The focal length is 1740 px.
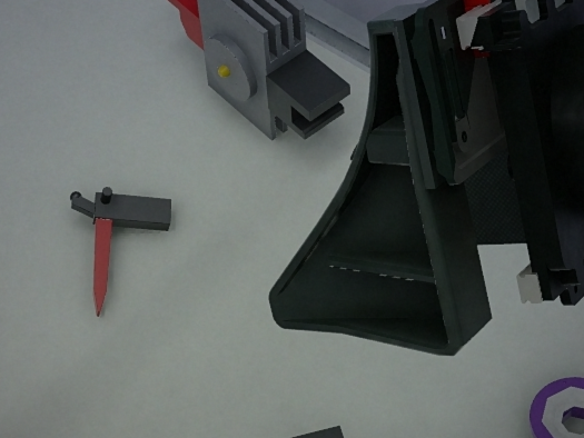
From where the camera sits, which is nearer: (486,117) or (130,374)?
(486,117)

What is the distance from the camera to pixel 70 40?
930mm

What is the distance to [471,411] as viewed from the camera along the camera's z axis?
30.60 inches

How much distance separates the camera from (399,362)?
0.80m

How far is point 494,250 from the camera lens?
0.83 meters

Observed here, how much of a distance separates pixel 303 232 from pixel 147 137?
102 mm

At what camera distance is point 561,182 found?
19.61 inches

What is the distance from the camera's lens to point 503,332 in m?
0.80

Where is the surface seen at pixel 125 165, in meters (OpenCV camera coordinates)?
(-0.084, -0.027, 0.875)

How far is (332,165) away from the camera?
86.8 centimetres

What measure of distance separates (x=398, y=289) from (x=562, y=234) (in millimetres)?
56

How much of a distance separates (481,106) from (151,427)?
1.076ft

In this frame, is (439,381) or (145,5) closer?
(439,381)

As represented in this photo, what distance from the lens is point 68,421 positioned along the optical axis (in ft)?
2.57

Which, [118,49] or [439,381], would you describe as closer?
[439,381]

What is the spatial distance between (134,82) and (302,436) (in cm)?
26.9

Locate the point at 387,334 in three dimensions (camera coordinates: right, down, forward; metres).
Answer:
(0.029, 0.034, 0.520)
